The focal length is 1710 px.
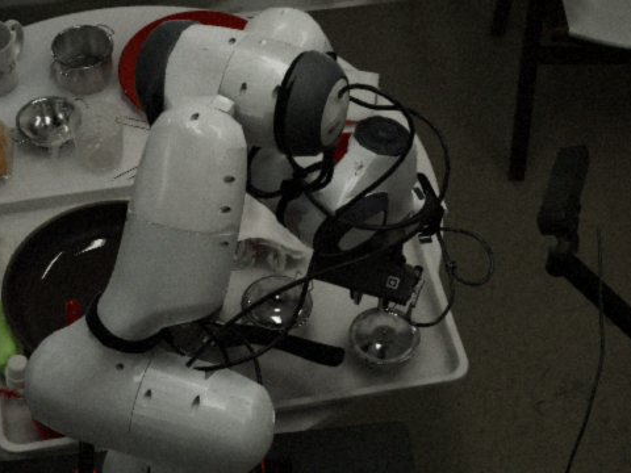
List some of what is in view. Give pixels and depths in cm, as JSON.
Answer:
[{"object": "silver container", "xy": [90, 54], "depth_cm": 274.7}, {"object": "clear plastic cup", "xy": [100, 154], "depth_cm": 254.6}, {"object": "round silver kitchenware", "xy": [392, 344], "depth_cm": 235.5}]

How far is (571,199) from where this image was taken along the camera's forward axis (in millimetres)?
1962

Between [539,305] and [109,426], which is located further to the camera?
[539,305]

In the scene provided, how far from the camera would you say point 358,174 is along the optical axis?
2020 millimetres

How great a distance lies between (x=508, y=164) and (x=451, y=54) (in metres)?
0.345

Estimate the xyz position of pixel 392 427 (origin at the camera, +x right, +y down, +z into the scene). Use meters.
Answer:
(0.095, 0.238, 2.124)

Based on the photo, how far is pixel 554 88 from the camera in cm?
374.9

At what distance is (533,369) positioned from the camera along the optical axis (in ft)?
10.720

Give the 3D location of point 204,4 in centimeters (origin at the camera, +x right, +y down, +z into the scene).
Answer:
(-24.9, -52.1, 382.8)

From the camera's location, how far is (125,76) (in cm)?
269.3

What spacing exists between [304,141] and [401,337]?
0.768 m

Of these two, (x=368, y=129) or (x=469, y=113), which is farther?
(x=469, y=113)

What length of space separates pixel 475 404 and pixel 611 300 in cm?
122.2

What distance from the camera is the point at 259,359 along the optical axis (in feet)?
7.772

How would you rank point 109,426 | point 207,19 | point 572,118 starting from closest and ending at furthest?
point 109,426 < point 207,19 < point 572,118

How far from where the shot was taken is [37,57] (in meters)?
2.748

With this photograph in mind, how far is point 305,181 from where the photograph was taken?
201.4cm

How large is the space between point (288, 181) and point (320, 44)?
0.152 meters
